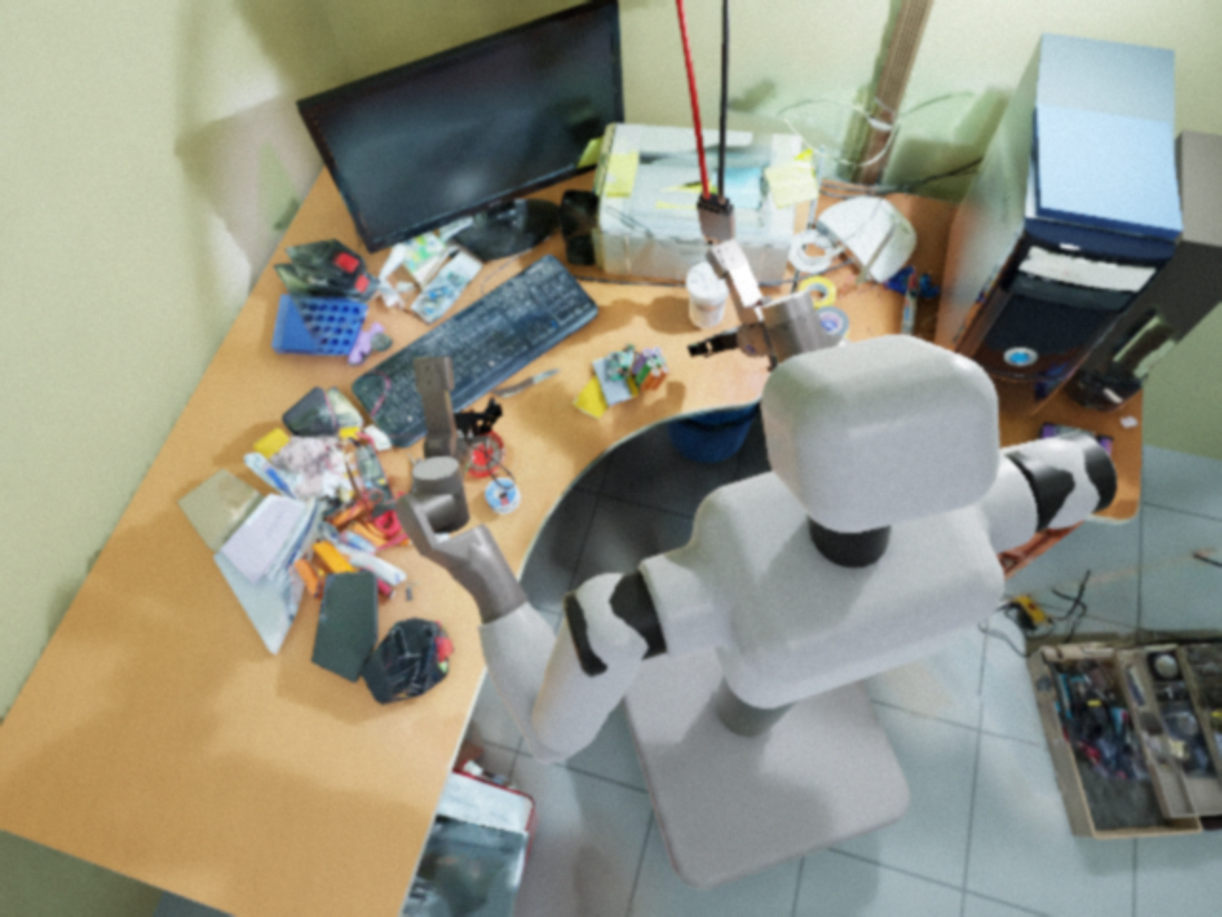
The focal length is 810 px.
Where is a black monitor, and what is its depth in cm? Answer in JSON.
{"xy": [518, 102], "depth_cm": 135.4}
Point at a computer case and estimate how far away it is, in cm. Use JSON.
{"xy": [1022, 268], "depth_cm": 104.9}
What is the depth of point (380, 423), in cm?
139.6
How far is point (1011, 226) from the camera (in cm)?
107.8
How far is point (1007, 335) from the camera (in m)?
1.165
